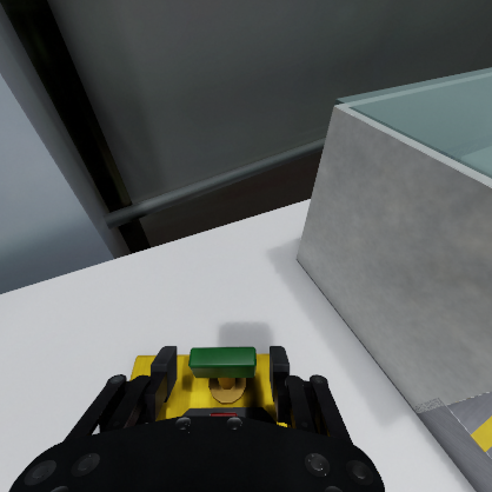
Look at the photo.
If the hand keeps moving straight where it points, how far until the fingertips are level with the green block handle? (Unit: millimetres) Answer in JSON. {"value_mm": 10}
Determine whether pixel 409,250 is within 300 mm of the end-effector fingertips. Answer in JSON. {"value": true}
Relative to the gripper's current aim, how far over and up or down is the green block handle? (Unit: millimetres) Answer in JSON. Count right and down as positive. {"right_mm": 1, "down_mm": 12}
